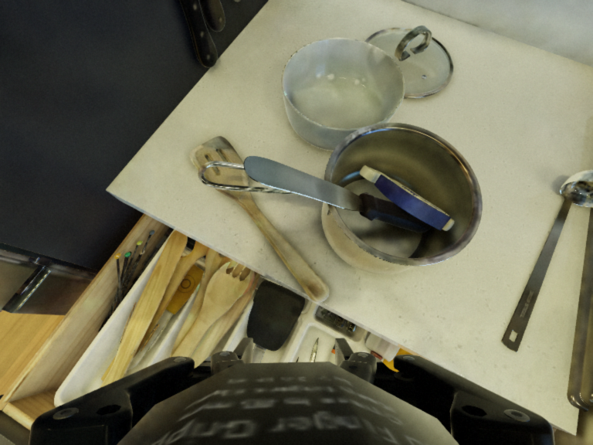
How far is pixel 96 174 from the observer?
37.7cm

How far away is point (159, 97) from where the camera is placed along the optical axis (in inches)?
16.43

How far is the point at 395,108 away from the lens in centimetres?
38.6

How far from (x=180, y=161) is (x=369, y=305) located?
0.34 metres

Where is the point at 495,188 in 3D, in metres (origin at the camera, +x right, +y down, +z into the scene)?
(0.306, -0.053, 0.422)

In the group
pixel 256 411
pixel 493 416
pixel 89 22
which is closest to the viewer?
pixel 256 411

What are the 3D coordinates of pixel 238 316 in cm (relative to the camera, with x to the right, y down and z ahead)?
(-9.6, 15.5, 45.3)

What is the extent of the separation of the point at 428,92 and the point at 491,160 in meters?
0.15

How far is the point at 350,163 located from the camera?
14.70 inches

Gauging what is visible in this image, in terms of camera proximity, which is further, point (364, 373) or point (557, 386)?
point (557, 386)

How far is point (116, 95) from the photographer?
352 mm

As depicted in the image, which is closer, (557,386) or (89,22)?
(89,22)

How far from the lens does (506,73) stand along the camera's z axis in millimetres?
509

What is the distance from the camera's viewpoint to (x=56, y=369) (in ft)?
1.39

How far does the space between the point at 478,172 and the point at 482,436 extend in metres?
0.45

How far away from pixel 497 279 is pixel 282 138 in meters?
0.37

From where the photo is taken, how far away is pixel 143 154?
0.42 m
